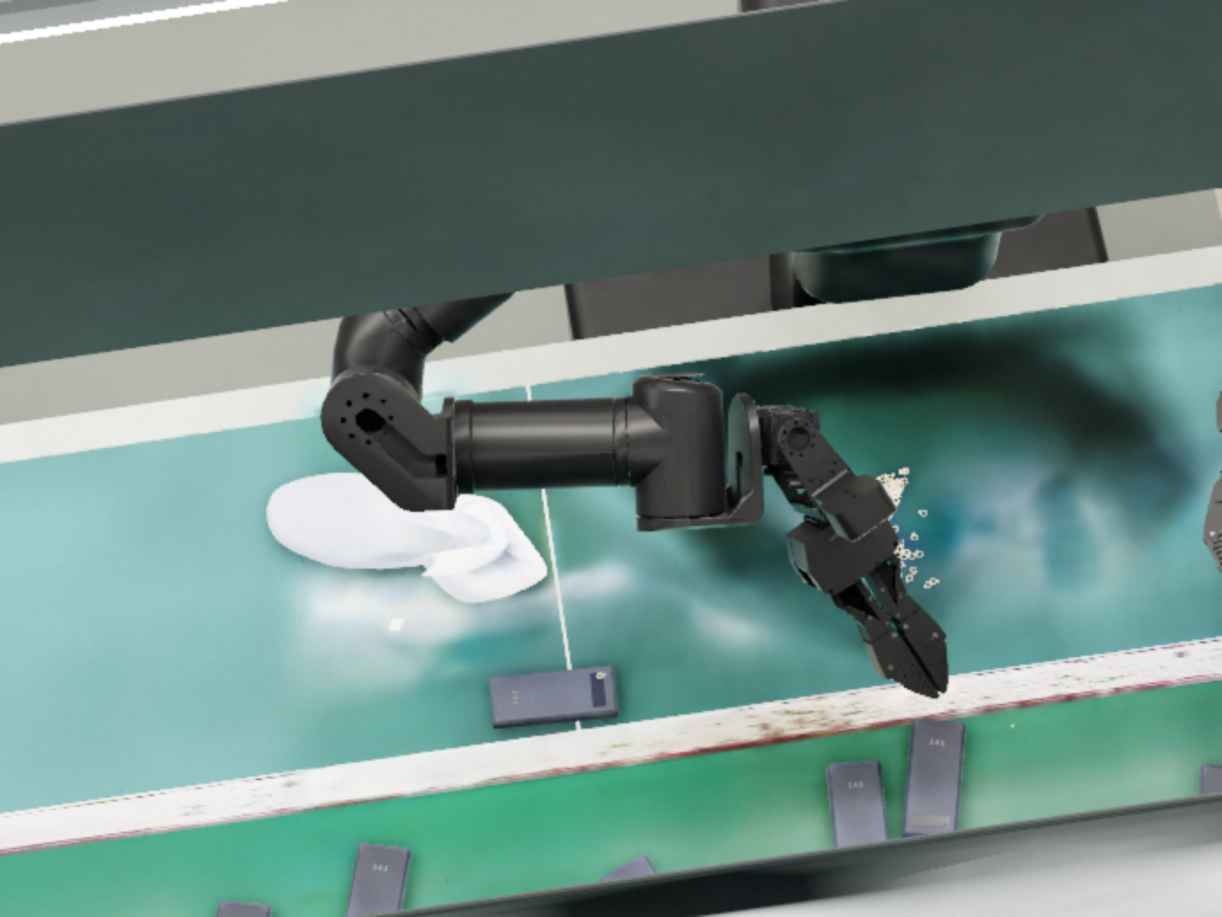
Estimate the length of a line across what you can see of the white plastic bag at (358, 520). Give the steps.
True size ≈ 15.4 cm
Edge pixels: (268, 520), (431, 520)
Size in pixels = 431 - 268 = 163 px
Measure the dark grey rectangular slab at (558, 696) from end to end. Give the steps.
True size ≈ 11.3 cm
Edge pixels: (490, 703), (616, 691)
Size in pixels = √((616 - 490)² + (703 - 691)²) = 127 px
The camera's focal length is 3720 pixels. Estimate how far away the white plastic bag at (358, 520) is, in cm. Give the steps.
Distance from the camera = focal length · true size / size in pixels = 3720 · 15.4 / 163 = 351.5 cm
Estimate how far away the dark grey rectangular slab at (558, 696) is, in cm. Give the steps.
Distance from the camera = focal length · true size / size in pixels = 3720 · 11.3 / 127 = 331.0 cm
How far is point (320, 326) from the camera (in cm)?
435.9
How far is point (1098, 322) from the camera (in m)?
3.452
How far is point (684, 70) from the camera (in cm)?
251.8
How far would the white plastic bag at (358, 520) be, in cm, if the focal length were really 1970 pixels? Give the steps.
Distance from the camera = focal length · true size / size in pixels = 1970 · 15.4 / 163 = 186.1 cm
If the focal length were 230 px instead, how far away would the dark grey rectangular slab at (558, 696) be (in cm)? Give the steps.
Distance from the camera = focal length · true size / size in pixels = 230 · 11.3 / 127 = 20.5 cm
